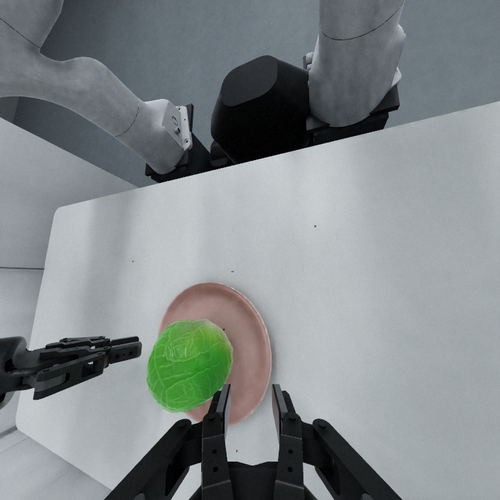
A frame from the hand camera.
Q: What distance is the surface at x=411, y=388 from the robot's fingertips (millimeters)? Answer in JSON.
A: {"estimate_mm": 192}
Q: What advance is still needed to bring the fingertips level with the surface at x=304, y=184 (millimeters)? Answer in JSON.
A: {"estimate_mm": 90}
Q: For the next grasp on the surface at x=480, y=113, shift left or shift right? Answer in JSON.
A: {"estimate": "right"}
